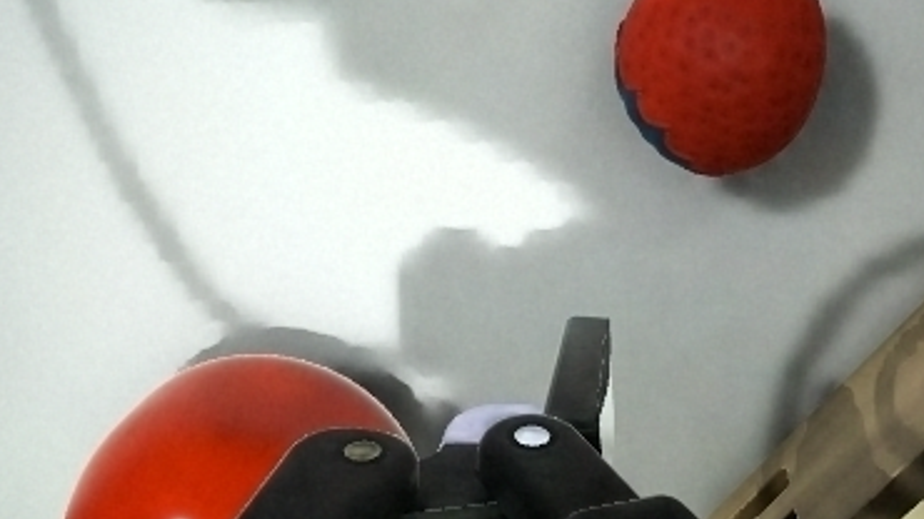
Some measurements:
The small red fruit located at [750, 11]: lateral and vertical shift needed to align the TCP (cm)? Answer in JSON. Count right and down as positive.
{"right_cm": -1.0, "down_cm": -5.1}
how much to move the arm left or right and up or down so it lines up with the spot at pixel [278, 48]
(in cm) Answer in JSON. Positive means right and down.
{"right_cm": -11.5, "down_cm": -3.8}
What advance is still needed to bring the fingertips level with the small red fruit located at [750, 11] (cm)? Answer in JSON.
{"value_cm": 4.7}
How far away from the fingertips is the spot at pixel [56, 265] (cm)? Answer in JSON.
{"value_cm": 19.8}
which direction should the robot hand go, and how much, to face the spot at pixel [283, 193] straight on
(in cm) Answer in JSON. Positive means right and down.
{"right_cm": -11.8, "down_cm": -0.3}
Given the gripper's current pointing direction, how far ahead of the fingertips is the spot at pixel [283, 193] (cm)? Answer in JSON.
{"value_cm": 8.6}
